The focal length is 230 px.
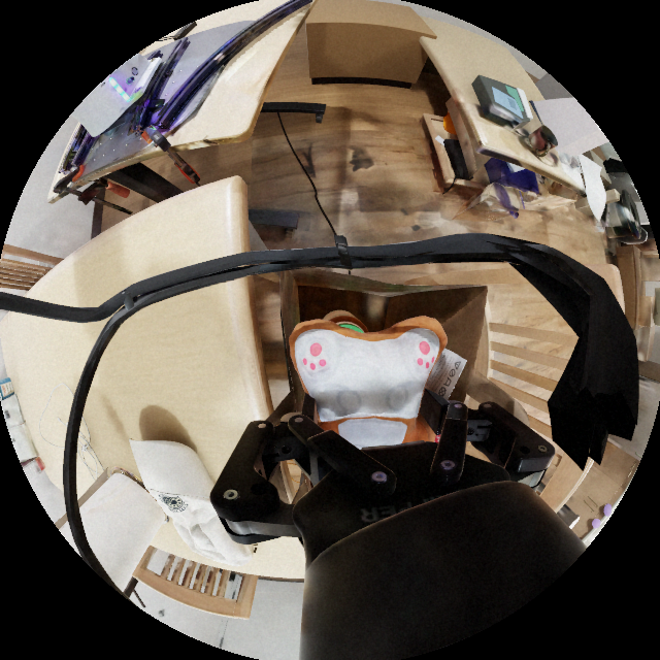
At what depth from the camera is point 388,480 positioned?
6.4 centimetres

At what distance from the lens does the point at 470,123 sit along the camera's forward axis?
0.464m

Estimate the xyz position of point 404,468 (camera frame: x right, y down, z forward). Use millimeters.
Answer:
(29, 53, 75)

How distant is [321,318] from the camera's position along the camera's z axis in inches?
21.02

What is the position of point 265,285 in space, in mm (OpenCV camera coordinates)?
(-280, -195, 971)

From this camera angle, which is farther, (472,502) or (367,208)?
(367,208)

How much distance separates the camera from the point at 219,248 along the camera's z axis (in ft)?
0.708

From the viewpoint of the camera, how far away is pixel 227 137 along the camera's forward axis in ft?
0.774

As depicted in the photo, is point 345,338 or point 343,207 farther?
point 343,207

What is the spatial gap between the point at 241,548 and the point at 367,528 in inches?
15.78

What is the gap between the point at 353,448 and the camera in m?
0.082

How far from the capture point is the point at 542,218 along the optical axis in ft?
3.026

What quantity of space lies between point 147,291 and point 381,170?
115.8 centimetres

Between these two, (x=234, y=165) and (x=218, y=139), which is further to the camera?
(x=234, y=165)

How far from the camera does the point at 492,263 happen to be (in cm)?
96.7

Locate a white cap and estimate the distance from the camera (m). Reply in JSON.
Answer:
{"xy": [179, 487], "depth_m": 0.205}

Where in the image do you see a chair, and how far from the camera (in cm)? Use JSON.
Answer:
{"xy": [249, 578], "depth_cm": 38.1}

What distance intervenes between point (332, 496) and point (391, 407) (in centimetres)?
6.8

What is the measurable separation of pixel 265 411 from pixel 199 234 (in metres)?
0.212
